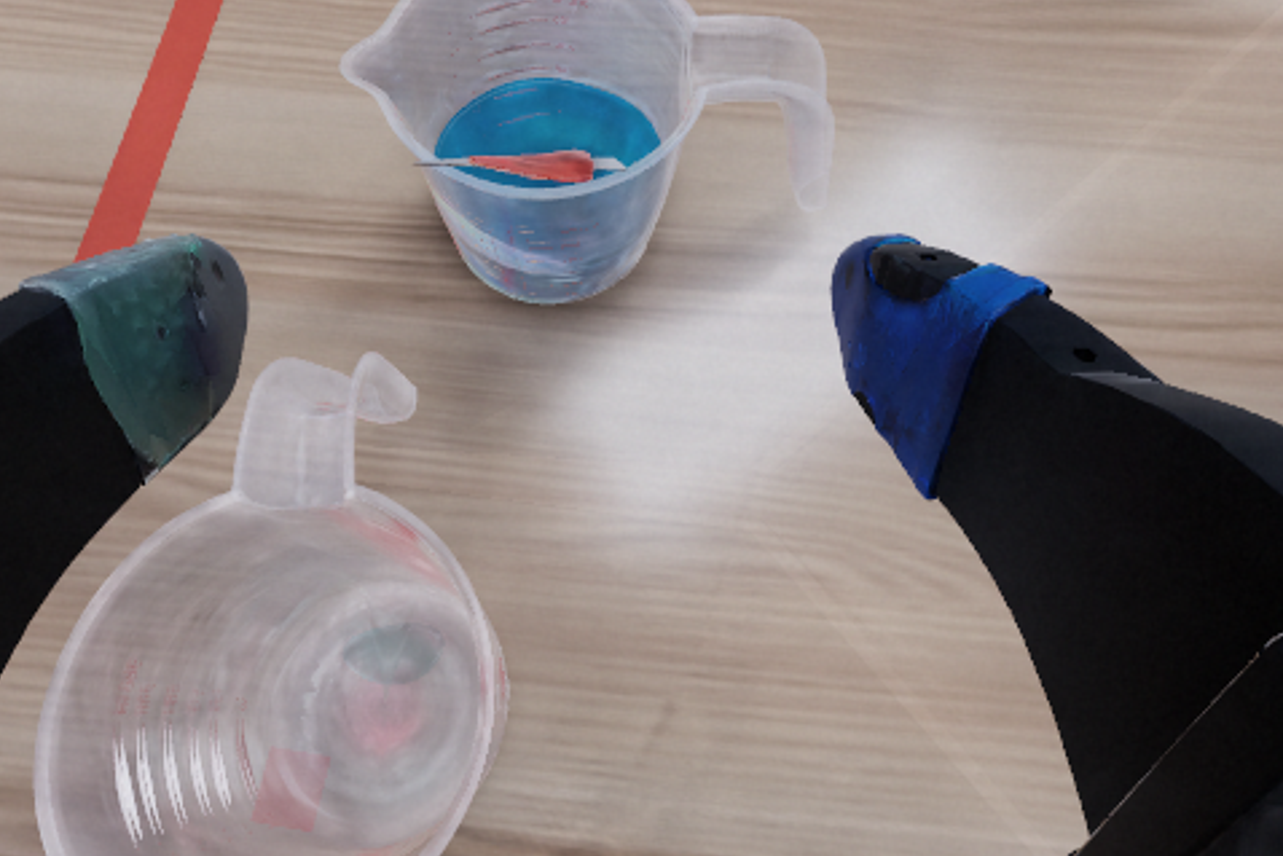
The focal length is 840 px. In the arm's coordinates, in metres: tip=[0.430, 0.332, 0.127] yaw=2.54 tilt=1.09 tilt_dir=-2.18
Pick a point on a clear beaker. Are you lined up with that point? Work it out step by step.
Clear beaker: pixel (556, 36)
Where the gripper would land if it went straight down: (582, 473)
Offset right in the picture ≈ -0.007 m
Offset up in the picture ≈ 0.138 m
Picture right, in the arm's axes = (cos(yaw), sin(yaw)) = (cos(2.54), sin(2.54)) = (-0.824, 0.566)
Picture up, in the arm's axes = (-sin(yaw), cos(yaw)) = (-0.566, -0.824)
Move = offset right × picture right + offset up × picture up = -0.007 × (-0.824, 0.566) + 0.138 × (-0.566, -0.824) = (-0.072, -0.118) m
Goal = tip + move = (0.430, 0.332) + (-0.072, -0.118) = (0.358, 0.214) m
Length of the move = √((-0.072)² + (-0.118)²) = 0.138 m
Lined up (within 0.02 m)? 0.138 ≥ 0.02, so no
